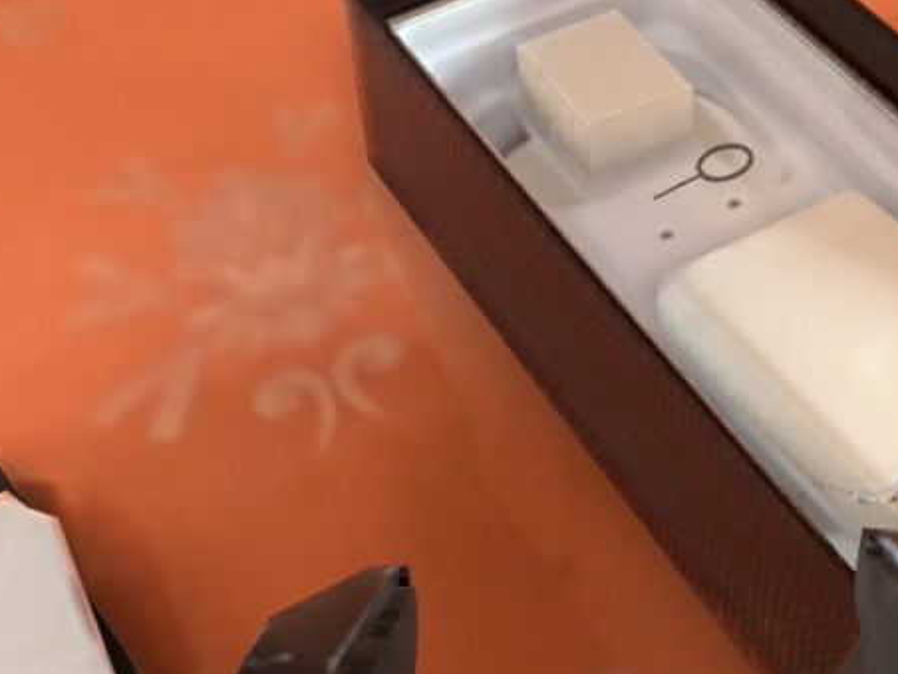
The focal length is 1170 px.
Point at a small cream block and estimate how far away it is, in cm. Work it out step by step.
Position in the image: (644, 102)
Edges: (581, 22), (633, 160)
Size in the image = √((633 − 581)² + (160 − 22)²) = 147 px
Actual size ≈ 3.6 cm
Distance = focal length × actual size / size in the image = 1170 × 3.6 / 147 = 28.7 cm
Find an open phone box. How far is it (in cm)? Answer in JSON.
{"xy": [658, 412], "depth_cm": 21.7}
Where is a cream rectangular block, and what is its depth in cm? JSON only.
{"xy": [849, 283], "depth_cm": 23.7}
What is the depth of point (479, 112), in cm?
28.8
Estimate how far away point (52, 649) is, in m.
0.22
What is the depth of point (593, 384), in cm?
24.1
